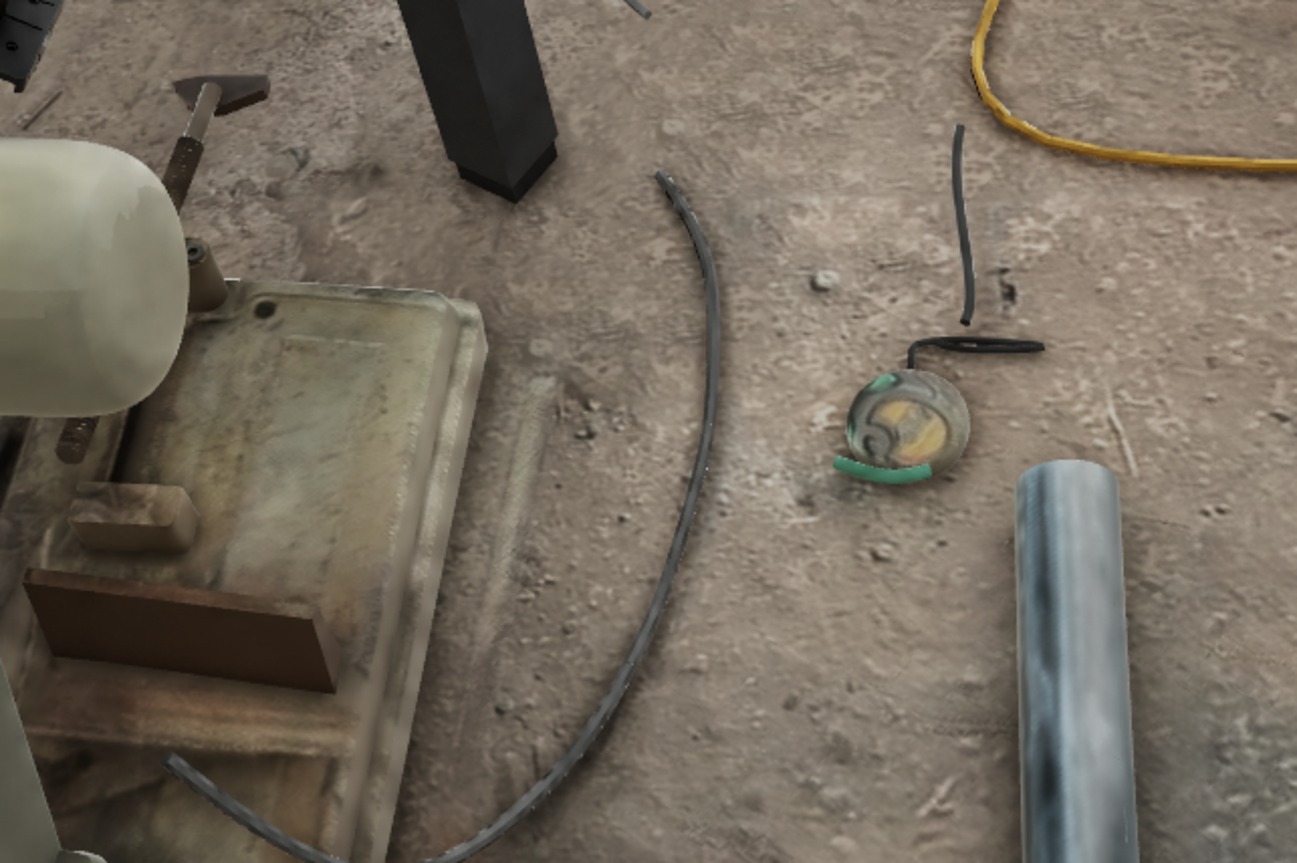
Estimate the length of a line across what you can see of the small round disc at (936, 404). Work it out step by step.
Real size ~ 5.1 cm
Endpoints: (893, 371), (969, 430)
Size in pixels = sqrt((969 - 893)**2 + (430 - 371)**2) = 96 px
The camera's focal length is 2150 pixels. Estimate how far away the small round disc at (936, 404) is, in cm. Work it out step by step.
Depth = focal length * real size / size in pixels = 2150 * 5.1 / 96 = 114.2 cm
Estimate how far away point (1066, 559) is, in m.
0.987
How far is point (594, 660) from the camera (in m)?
1.043
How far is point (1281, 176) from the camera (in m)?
1.153
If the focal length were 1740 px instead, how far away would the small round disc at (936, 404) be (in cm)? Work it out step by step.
Depth = focal length * real size / size in pixels = 1740 * 5.1 / 96 = 92.4 cm
